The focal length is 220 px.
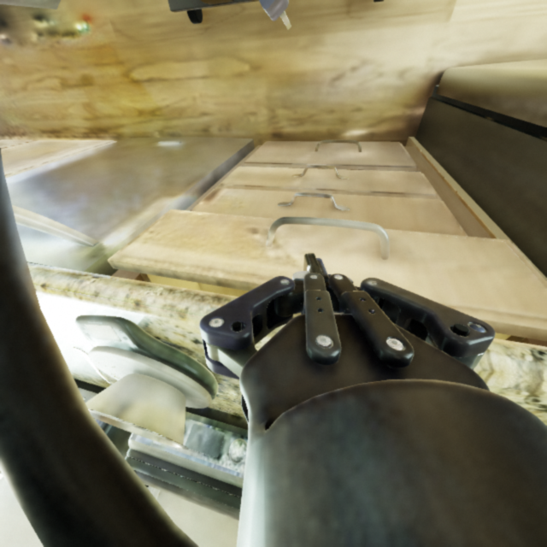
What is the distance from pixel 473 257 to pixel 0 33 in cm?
175.4

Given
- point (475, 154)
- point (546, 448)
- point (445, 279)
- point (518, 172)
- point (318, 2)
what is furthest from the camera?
point (318, 2)

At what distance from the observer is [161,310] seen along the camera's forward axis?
0.682ft

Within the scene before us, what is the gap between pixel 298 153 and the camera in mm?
655

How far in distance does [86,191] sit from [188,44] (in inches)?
27.08

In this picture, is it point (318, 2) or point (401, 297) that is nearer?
point (401, 297)

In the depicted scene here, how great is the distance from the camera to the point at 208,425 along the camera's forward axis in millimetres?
390

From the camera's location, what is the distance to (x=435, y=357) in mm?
80

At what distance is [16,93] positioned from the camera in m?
1.03

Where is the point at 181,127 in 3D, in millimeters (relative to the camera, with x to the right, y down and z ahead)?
(-405, -642, 953)

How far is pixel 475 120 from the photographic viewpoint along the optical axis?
44.1cm

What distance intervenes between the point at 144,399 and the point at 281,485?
0.840 feet

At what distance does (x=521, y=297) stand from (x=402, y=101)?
828 mm

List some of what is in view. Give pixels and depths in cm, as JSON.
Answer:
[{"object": "bowl", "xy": [129, 395], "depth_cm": 22.9}]

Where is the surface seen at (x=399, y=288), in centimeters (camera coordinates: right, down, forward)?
(6.9, 0.8, 11.8)

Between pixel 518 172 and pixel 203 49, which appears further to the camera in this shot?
pixel 203 49

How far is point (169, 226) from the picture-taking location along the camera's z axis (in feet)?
1.03

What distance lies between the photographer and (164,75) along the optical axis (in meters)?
0.84
